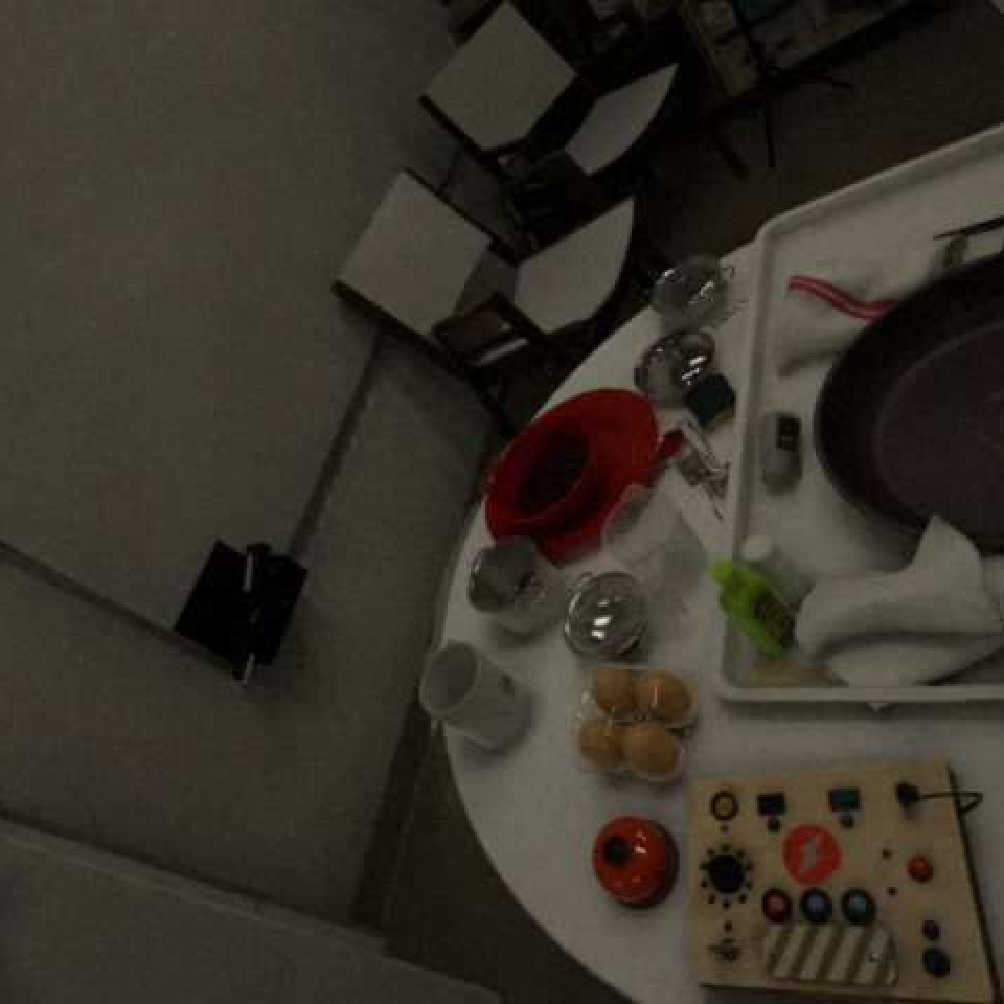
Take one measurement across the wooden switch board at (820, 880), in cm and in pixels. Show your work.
Real size ≈ 19.6 cm
Endpoints: (688, 880), (976, 880)
Size in pixels = 976 − 688 = 288 px
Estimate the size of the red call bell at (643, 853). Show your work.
Real size ≈ 7.1 cm
Endpoints: (606, 890), (667, 830)
Size in pixels = √((667 − 606)² + (890 − 830)²) = 86 px
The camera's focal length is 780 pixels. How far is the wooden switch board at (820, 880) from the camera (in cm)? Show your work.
Depth = focal length × real size / size in pixels = 780 × 19.6 / 288 = 53.1 cm
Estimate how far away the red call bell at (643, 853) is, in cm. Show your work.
Depth = focal length × real size / size in pixels = 780 × 7.1 / 86 = 64.4 cm
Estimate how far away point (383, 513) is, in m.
1.979
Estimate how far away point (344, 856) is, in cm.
167.9
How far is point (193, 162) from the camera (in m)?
1.724
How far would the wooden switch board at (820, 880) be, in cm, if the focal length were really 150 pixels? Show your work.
Depth = focal length × real size / size in pixels = 150 × 19.6 / 288 = 10.2 cm
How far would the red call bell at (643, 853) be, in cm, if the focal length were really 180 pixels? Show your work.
Depth = focal length × real size / size in pixels = 180 × 7.1 / 86 = 14.9 cm
